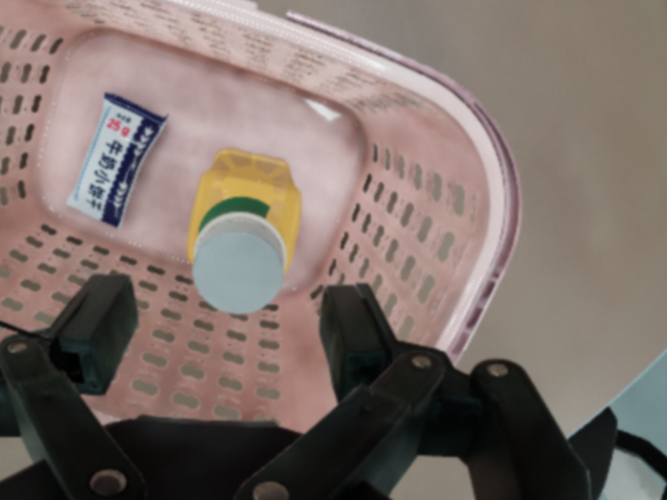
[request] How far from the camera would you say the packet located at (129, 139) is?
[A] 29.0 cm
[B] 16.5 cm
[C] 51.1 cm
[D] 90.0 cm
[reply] [A]
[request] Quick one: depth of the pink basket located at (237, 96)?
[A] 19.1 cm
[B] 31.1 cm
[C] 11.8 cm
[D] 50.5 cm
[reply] [B]
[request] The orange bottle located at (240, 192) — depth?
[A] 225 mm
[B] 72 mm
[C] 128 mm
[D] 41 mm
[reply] [A]
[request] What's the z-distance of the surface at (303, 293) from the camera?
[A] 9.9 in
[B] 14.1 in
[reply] [B]
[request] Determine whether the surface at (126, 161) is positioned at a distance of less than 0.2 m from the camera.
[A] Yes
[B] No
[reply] [B]
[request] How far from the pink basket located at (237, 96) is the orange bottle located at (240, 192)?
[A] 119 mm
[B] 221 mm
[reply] [A]
